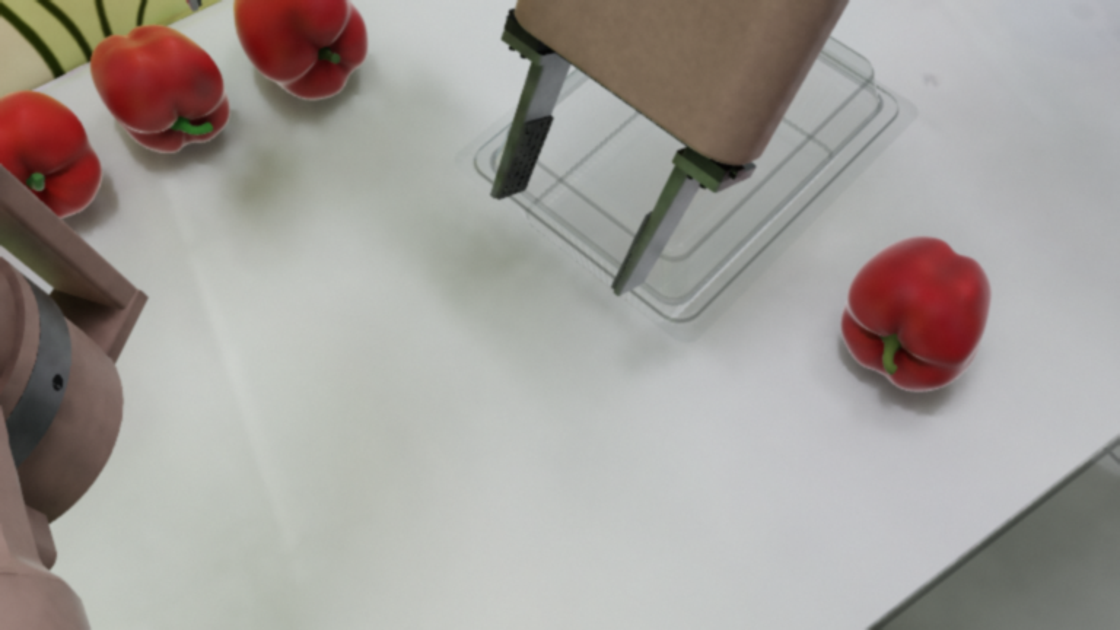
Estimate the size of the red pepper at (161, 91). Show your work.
Real size ≈ 7.9 cm
Edge pixels: (139, 26), (181, 148)
Size in the image = sqrt((181 - 139)^2 + (148 - 26)^2) = 129 px
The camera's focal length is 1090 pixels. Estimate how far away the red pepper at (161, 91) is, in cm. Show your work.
Depth = focal length * real size / size in the image = 1090 * 7.9 / 129 = 66.8 cm
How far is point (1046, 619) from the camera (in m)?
1.304
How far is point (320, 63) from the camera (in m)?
0.713
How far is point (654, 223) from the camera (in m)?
0.544
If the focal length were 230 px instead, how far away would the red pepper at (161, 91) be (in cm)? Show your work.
Depth = focal length * real size / size in the image = 230 * 7.9 / 129 = 14.1 cm
